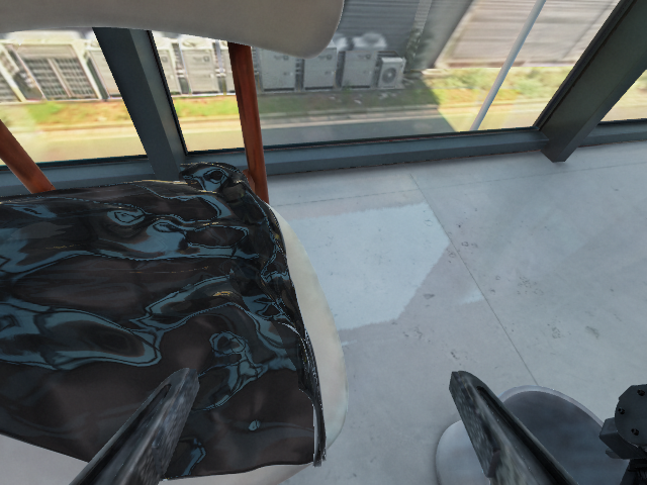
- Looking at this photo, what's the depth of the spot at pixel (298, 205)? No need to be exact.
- 1.02 meters
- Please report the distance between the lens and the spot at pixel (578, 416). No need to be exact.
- 0.51 meters
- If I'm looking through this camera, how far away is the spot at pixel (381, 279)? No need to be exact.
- 0.89 meters
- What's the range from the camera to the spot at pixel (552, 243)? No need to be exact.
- 1.03 meters
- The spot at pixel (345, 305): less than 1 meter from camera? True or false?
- true
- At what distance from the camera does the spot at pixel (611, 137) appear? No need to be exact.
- 1.40 meters
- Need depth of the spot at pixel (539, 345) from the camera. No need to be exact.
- 0.81 meters
